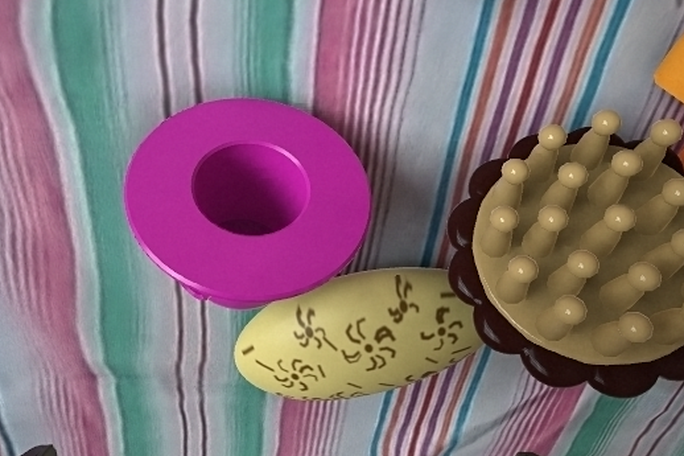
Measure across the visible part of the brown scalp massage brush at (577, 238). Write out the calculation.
Actual size ≈ 6.4 cm
Endpoints: (577, 129), (577, 385)
Apparent size = 385 - 129 = 256 px
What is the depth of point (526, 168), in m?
0.12
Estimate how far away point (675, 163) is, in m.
0.14
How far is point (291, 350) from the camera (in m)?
0.16
